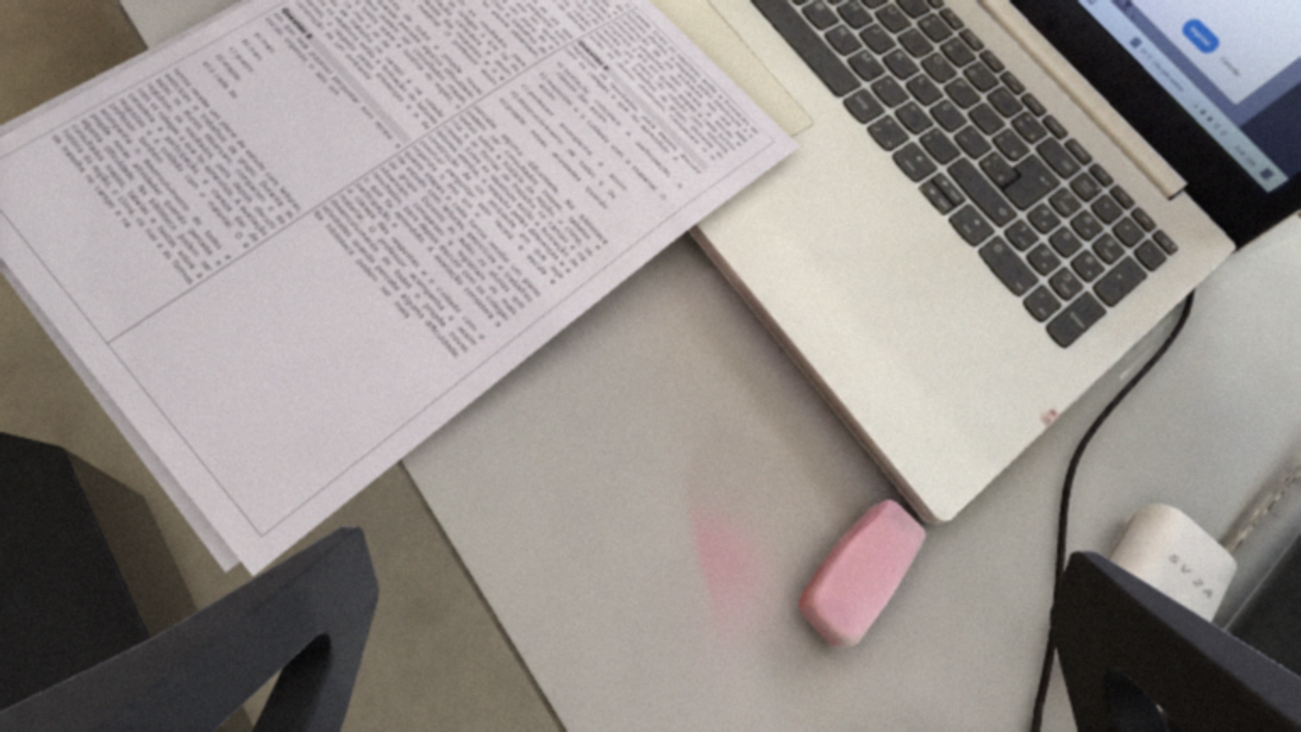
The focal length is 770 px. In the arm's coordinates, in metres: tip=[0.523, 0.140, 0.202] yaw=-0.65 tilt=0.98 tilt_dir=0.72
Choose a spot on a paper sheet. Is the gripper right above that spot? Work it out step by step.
Paper sheet: at (207, 537)
Spot straight below the gripper: (555, 641)
Gap right in the image: about -0.127 m
Gap up in the image: about 0.029 m
Image right, in the arm's axes = (cos(yaw), sin(yaw)) = (cos(-0.65), sin(-0.65)) = (0.796, -0.605)
Image up, in the arm's axes = (-sin(yaw), cos(yaw)) = (0.605, 0.796)
Move = gap right * image right + gap up * image up = -0.127 * (0.796, -0.605) + 0.029 * (0.605, 0.796) = (-0.084, 0.100) m
Goal = tip + move = (0.523, 0.140) + (-0.084, 0.100) = (0.439, 0.240) m
Distance to move = sqrt((-0.084)^2 + 0.100^2) = 0.131 m
Lined up (within 0.02 m)? 0.131 >= 0.02, so no
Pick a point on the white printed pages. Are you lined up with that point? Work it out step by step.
White printed pages: at (283, 253)
Spot straight below the gripper: (555, 641)
Gap right in the image: about -0.124 m
Gap up in the image: about 0.141 m
Image right, in the arm's axes = (cos(yaw), sin(yaw)) = (cos(-0.65), sin(-0.65)) = (0.796, -0.605)
Image up, in the arm's axes = (-sin(yaw), cos(yaw)) = (0.605, 0.796)
Move = gap right * image right + gap up * image up = -0.124 * (0.796, -0.605) + 0.141 * (0.605, 0.796) = (-0.013, 0.187) m
Goal = tip + move = (0.523, 0.140) + (-0.013, 0.187) = (0.510, 0.327) m
Distance to move = sqrt((-0.013)^2 + 0.187^2) = 0.187 m
Lined up (within 0.02 m)? 0.187 >= 0.02, so no
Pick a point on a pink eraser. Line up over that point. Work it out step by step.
Pink eraser: at (858, 554)
Spot straight below the gripper: (555, 641)
Gap right in the image: about 0.116 m
Gap up in the image: about 0.038 m
Image right, in the arm's axes = (cos(yaw), sin(yaw)) = (cos(-0.65), sin(-0.65)) = (0.796, -0.605)
Image up, in the arm's axes = (-sin(yaw), cos(yaw)) = (0.605, 0.796)
Move = gap right * image right + gap up * image up = 0.116 * (0.796, -0.605) + 0.038 * (0.605, 0.796) = (0.115, -0.040) m
Goal = tip + move = (0.523, 0.140) + (0.115, -0.040) = (0.638, 0.100) m
Distance to move = sqrt(0.115^2 + (-0.040)^2) = 0.122 m
Lined up already (within 0.02 m)? 0.122 >= 0.02, so no
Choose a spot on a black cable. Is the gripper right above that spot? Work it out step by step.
Black cable: at (1149, 365)
Spot straight below the gripper: (555, 641)
Gap right in the image: about 0.292 m
Gap up in the image: about 0.149 m
Image right, in the arm's axes = (cos(yaw), sin(yaw)) = (cos(-0.65), sin(-0.65)) = (0.796, -0.605)
Image up, in the arm's axes = (-sin(yaw), cos(yaw)) = (0.605, 0.796)
Move = gap right * image right + gap up * image up = 0.292 * (0.796, -0.605) + 0.149 * (0.605, 0.796) = (0.323, -0.058) m
Goal = tip + move = (0.523, 0.140) + (0.323, -0.058) = (0.846, 0.082) m
Distance to move = sqrt(0.323^2 + (-0.058)^2) = 0.328 m
Lined up (within 0.02 m)? 0.328 >= 0.02, so no
